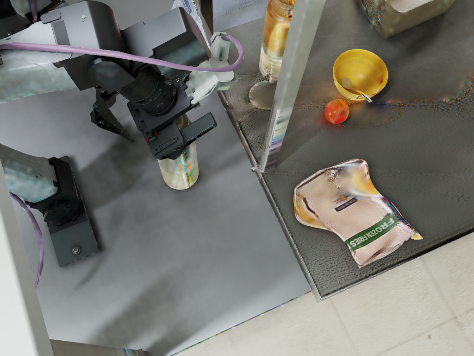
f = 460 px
What does the red tomato measure across? -> around 1.9 in
Where along the depth axis is the red tomato, counting from the camera? -> around 36.5 in
In three-dimensional space, how far apart are the red tomato seen at (337, 114) and the yellow round container seen at (369, 73)? -> around 5.5 in
